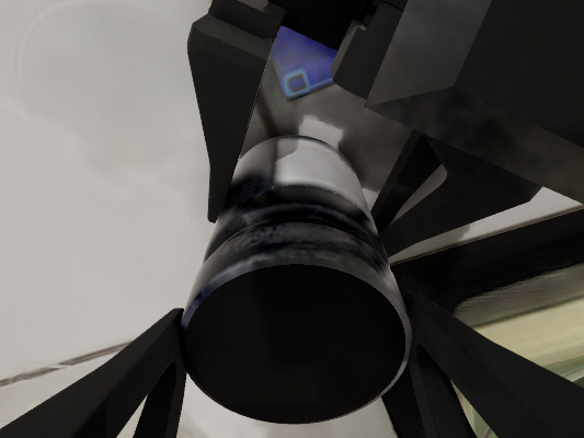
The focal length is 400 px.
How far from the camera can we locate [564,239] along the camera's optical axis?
210 millimetres

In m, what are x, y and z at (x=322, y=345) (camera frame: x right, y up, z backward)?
(0.008, -0.034, -0.109)

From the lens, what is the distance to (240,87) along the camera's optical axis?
0.104 meters

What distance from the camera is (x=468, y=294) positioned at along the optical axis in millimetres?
205

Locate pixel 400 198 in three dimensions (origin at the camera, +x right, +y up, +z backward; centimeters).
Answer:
(4.6, 0.9, -17.2)

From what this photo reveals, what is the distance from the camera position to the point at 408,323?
0.106 metres

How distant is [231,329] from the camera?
4.16 inches

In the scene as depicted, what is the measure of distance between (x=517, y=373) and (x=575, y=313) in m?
0.131

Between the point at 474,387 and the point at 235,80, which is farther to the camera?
the point at 235,80

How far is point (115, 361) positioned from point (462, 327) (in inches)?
2.91

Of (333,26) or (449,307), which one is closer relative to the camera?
(333,26)

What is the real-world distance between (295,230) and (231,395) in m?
0.055

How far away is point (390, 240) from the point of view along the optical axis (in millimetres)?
153

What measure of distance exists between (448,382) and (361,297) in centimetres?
3.0

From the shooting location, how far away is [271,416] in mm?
124

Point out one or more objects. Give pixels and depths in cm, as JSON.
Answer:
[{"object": "black jar lid", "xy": [332, 303], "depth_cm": 10.2}]

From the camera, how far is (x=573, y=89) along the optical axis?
0.113 ft
